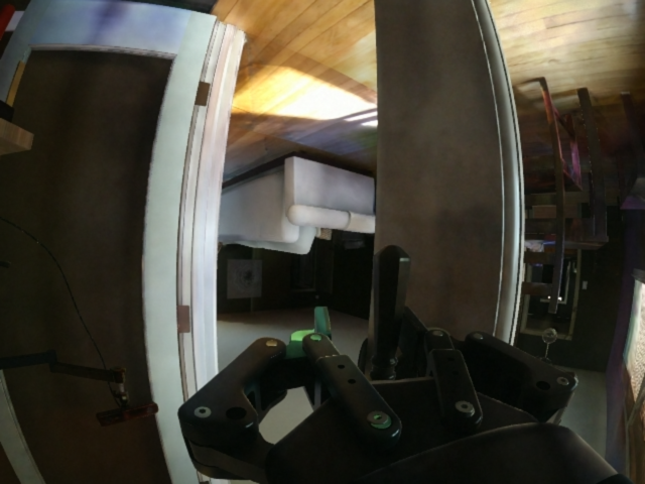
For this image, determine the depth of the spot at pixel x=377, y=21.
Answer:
I'd estimate 23.3cm.
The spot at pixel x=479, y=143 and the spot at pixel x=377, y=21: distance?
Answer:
Best guess: 17.8cm.
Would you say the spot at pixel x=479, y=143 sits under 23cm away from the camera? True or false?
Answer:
True
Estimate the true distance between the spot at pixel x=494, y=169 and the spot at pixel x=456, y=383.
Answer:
About 13.5cm, straight-line.
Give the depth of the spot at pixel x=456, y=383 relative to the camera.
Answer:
Roughly 8.0cm.
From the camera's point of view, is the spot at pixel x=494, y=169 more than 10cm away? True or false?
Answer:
True
